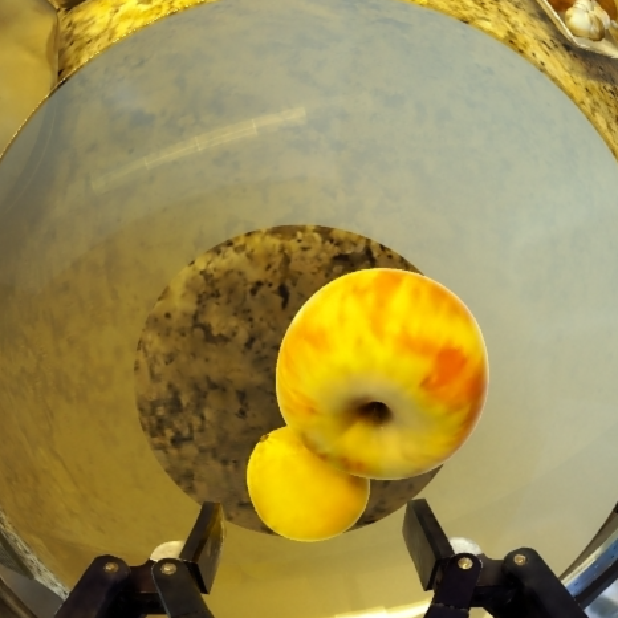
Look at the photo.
the surface at x=295, y=505 camera depth: 107 millimeters.
depth at the surface at x=346, y=334: 86 millimeters.
the surface at x=430, y=576 camera distance: 71 millimeters.
the surface at x=364, y=429 depth estimate: 96 millimeters.
nearest pick (the surface at x=272, y=464, the surface at x=525, y=565): The surface at x=525, y=565.
depth of the surface at x=289, y=332: 106 millimeters.
line length the surface at x=525, y=565 to the surface at x=430, y=576: 33 millimeters.
